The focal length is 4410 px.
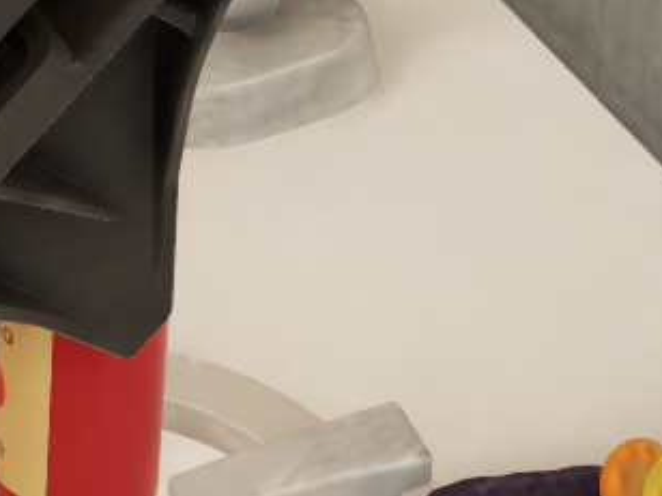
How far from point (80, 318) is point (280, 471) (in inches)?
3.74

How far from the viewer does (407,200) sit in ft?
3.056

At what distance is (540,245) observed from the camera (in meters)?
0.922

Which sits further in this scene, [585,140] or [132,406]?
[585,140]

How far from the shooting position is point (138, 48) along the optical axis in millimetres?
715

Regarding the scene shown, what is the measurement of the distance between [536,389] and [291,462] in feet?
0.239

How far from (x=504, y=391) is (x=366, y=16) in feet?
0.362

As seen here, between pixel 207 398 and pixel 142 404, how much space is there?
9.0cm

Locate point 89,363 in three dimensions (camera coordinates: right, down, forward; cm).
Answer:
(-4.2, 2.0, 76.6)

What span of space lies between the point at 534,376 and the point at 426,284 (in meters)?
0.034

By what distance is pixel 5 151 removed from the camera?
27.14 inches

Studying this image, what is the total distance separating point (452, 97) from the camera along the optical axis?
3.143ft

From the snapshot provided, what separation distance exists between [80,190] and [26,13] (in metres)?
0.050

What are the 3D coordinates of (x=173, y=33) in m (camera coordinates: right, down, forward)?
(-0.025, -0.035, 0.710)

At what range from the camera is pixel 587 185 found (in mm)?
938

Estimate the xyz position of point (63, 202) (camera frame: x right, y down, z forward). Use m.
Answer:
(-0.044, -0.007, 0.718)

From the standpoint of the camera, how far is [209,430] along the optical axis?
0.868m

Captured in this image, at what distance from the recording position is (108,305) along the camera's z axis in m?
0.753

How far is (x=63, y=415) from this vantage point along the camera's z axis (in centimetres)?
77.4
